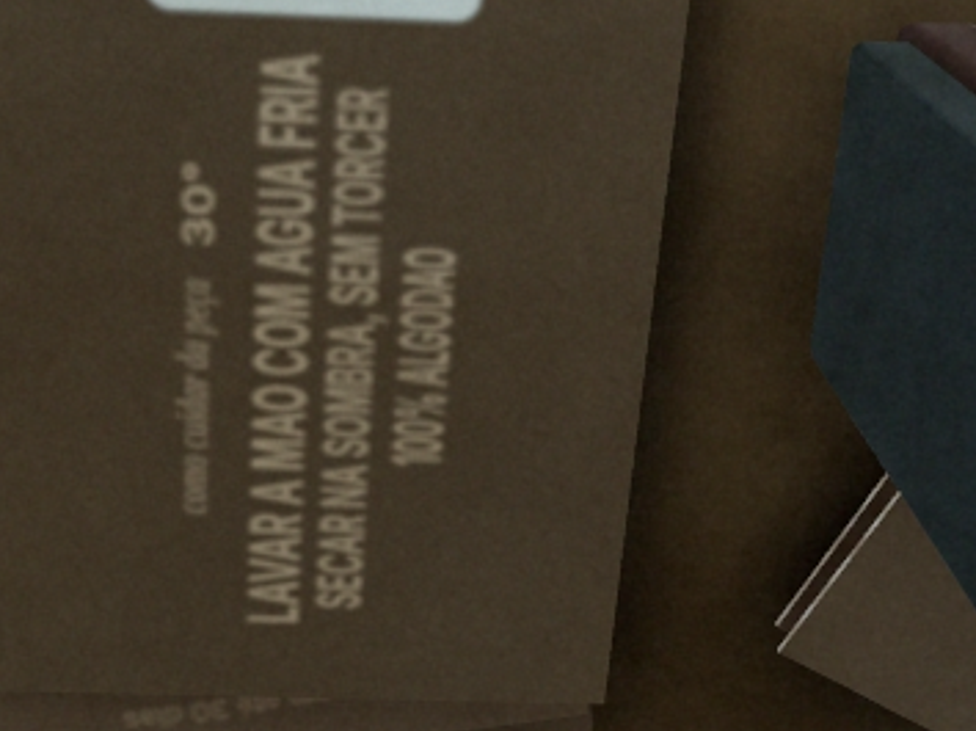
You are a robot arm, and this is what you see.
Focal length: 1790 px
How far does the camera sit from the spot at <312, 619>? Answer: about 5.4 in
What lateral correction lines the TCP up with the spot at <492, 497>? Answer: right by 0.5 in
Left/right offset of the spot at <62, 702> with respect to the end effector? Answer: left by 0.8 in
